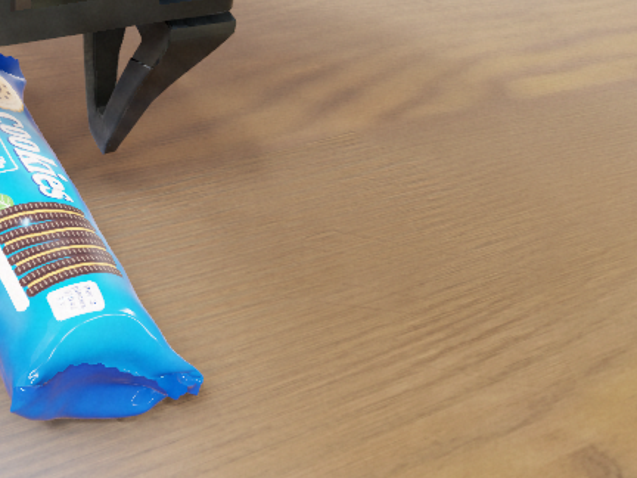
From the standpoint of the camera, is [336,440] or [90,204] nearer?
[336,440]

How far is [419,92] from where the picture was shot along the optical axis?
458 millimetres

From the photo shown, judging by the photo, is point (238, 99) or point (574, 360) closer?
point (574, 360)

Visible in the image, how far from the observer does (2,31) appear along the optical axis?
228 mm

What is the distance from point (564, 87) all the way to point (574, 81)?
0.45 inches

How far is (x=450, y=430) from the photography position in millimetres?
296

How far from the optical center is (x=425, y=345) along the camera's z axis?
0.323 meters

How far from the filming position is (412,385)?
0.307m

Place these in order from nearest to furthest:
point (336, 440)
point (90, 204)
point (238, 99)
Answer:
point (336, 440)
point (90, 204)
point (238, 99)

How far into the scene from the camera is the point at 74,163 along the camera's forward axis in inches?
14.33

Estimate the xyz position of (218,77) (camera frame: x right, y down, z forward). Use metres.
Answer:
(-0.046, -0.075, 0.433)

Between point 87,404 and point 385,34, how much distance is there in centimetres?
30.4

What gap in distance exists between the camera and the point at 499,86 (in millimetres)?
478

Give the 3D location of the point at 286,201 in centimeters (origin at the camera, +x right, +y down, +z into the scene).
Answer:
(-1.3, -1.5, 37.1)

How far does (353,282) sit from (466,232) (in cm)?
6.2

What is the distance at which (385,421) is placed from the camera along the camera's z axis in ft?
0.963

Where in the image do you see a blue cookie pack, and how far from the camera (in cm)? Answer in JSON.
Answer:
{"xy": [31, 236], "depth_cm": 26.9}

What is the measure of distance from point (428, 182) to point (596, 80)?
15.8cm
